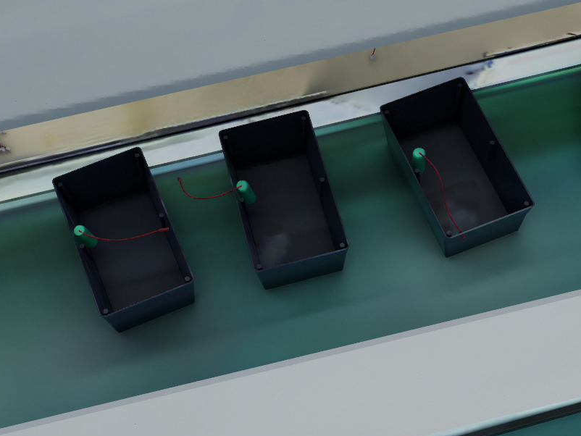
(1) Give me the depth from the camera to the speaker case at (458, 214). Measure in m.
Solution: 1.82
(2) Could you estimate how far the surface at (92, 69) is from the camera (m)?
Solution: 1.22
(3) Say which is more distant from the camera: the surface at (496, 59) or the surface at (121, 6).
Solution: surface at (496, 59)
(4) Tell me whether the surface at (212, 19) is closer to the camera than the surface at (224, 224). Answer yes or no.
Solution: yes
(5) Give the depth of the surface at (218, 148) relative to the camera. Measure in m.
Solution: 1.91
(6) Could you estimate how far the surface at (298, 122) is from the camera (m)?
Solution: 1.84
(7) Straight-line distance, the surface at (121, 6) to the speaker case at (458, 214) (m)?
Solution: 0.84
